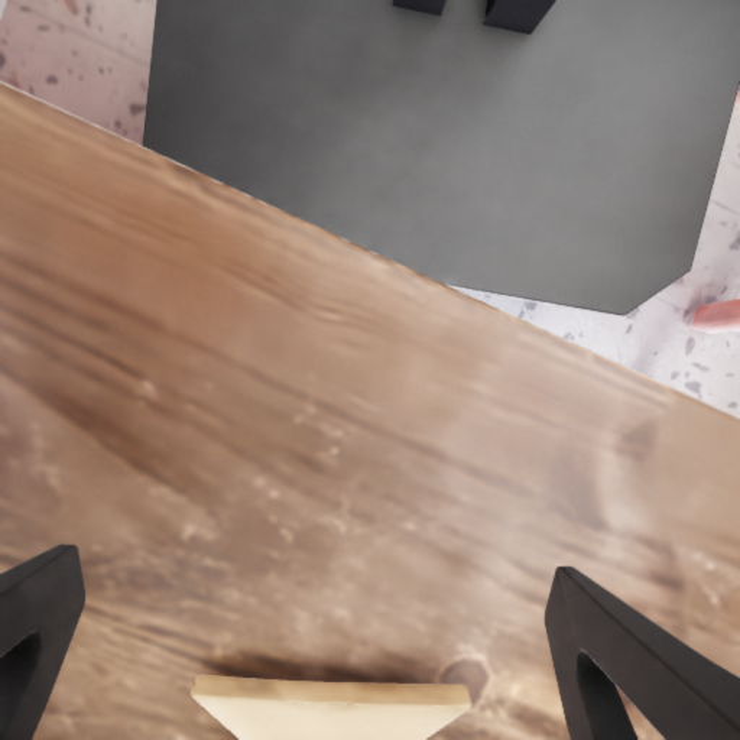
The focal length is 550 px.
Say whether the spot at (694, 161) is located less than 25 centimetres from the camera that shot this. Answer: No.
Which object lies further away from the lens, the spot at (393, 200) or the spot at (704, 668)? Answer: The spot at (393, 200), it's more distant.
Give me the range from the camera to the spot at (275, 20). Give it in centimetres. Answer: 54.9 centimetres, roughly.
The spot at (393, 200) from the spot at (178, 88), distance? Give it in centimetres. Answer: Roughly 24.5 centimetres in a straight line.
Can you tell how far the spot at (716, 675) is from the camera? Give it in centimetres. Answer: I'd estimate 6.9 centimetres.
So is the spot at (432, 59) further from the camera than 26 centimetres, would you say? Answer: Yes.
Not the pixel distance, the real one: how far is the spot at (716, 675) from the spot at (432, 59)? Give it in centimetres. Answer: Looks like 60.8 centimetres.
